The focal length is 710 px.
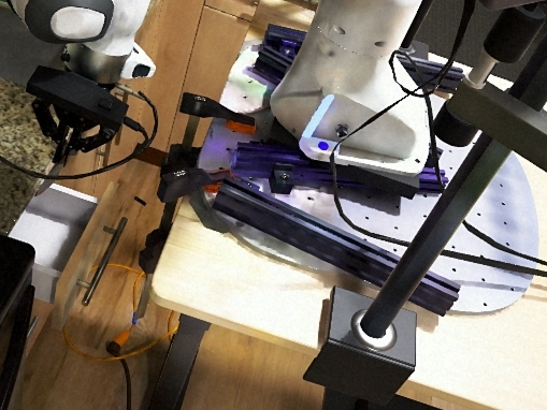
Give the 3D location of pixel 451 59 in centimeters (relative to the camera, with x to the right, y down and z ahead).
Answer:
(16.7, -13.7, 66.4)

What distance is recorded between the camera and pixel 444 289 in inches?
31.79

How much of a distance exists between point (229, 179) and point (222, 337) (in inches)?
52.84

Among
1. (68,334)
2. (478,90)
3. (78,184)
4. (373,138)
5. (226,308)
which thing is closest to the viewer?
(478,90)

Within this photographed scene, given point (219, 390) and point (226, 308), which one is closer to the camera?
point (226, 308)

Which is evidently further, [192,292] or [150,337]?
[150,337]

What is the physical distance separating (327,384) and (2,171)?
0.69m

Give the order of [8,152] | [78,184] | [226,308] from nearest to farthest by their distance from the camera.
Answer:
[226,308] < [8,152] < [78,184]

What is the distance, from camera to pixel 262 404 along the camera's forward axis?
1.99m

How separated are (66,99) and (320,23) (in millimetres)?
350

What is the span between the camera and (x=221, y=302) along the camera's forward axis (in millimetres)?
764

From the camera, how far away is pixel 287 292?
0.80 meters

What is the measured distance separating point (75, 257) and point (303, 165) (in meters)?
0.45

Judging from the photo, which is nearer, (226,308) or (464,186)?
(464,186)

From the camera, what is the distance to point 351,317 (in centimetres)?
77.6

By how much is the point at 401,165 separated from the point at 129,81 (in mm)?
1100

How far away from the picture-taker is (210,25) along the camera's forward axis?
79.76 inches

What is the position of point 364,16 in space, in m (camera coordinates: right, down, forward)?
(0.101, -0.210, 0.785)

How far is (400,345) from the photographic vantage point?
0.77 meters

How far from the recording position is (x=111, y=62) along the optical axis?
3.139 feet

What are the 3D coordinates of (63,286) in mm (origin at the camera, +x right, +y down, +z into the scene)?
(-326, 126, 1089)

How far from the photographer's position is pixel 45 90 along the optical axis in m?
0.91

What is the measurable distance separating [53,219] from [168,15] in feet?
3.10
